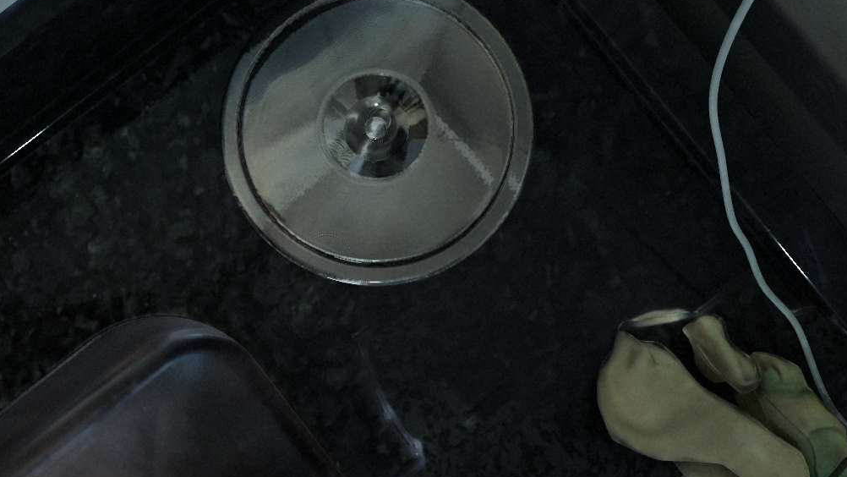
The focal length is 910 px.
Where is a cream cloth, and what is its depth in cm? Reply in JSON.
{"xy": [764, 462], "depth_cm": 58.8}
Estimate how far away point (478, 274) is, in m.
0.67
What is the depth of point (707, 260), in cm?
66.6
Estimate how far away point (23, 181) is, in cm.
68.1
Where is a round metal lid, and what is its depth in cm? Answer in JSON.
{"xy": [367, 112], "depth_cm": 68.5}
